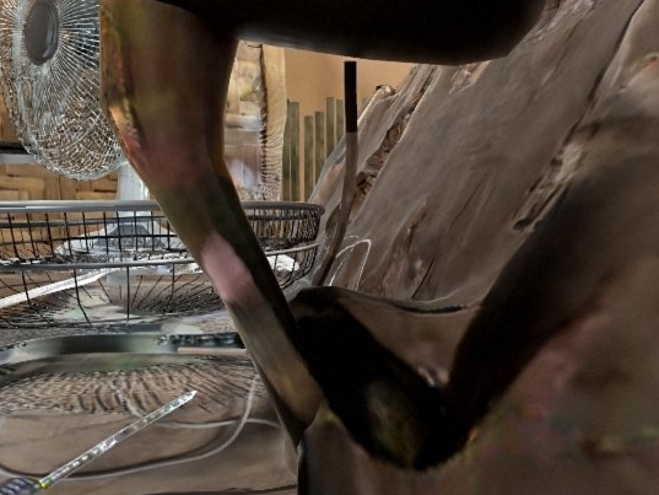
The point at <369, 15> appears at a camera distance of 22.1 cm.
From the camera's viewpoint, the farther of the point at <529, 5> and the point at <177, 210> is the point at <177, 210>.
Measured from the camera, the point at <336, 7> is 22.2 cm away.
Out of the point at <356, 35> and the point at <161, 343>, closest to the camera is the point at <356, 35>.
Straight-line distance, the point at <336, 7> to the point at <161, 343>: 39.2 cm.
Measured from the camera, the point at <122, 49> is 25.3 cm away.
